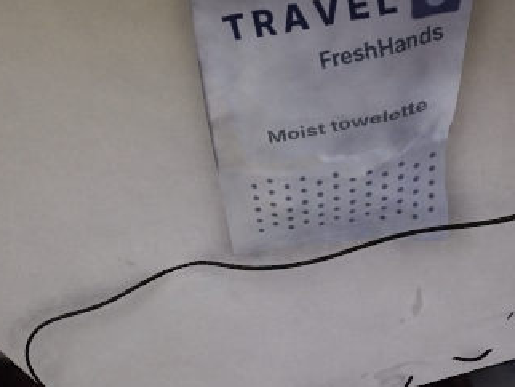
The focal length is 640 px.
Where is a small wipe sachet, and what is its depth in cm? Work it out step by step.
Position in the image: (288, 67)
Endpoints: (207, 119), (458, 92)
Size in the image = √((458 - 207)² + (119 - 92)²) = 252 px
Real size ≈ 6.0 cm
Depth = focal length · real size / size in the image = 640 · 6.0 / 252 = 15.2 cm
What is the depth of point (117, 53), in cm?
14.4
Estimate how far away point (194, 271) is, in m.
0.193
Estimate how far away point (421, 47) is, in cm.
14.2
